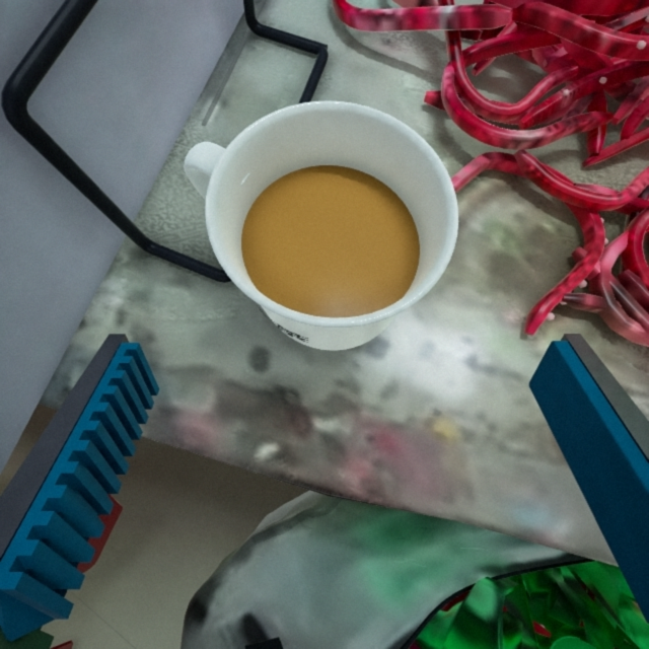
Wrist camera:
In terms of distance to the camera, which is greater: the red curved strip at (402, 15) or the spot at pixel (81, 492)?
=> the red curved strip at (402, 15)
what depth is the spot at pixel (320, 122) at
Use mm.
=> 128mm
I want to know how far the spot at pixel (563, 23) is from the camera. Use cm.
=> 17.8cm
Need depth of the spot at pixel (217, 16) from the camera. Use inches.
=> 8.2in
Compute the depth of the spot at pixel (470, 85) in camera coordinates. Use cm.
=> 19.9cm
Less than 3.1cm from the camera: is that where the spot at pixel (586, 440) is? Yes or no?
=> no
